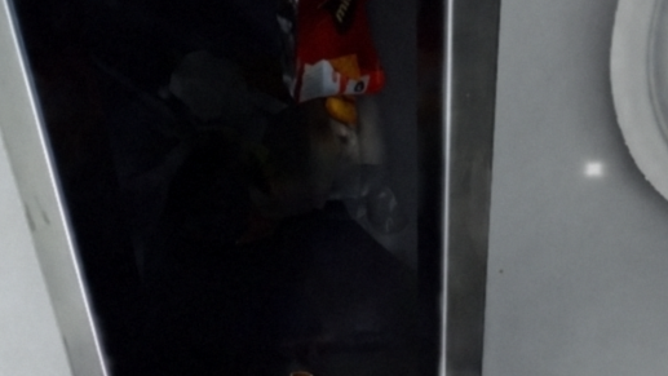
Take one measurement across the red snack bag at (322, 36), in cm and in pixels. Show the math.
Physical size ~ 9.3 cm
Edge pixels: (278, 38), (370, 35)
Apparent size = sqrt((370 - 278)**2 + (38 - 35)**2) = 92 px
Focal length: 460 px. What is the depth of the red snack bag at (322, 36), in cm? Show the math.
Depth = focal length * physical size / apparent size = 460 * 9.3 / 92 = 46.5 cm
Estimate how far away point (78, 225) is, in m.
0.196
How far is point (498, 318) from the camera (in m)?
0.199
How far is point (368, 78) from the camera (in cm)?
45.7
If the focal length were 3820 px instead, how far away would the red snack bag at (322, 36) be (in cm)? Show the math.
Depth = focal length * physical size / apparent size = 3820 * 9.3 / 92 = 386.2 cm
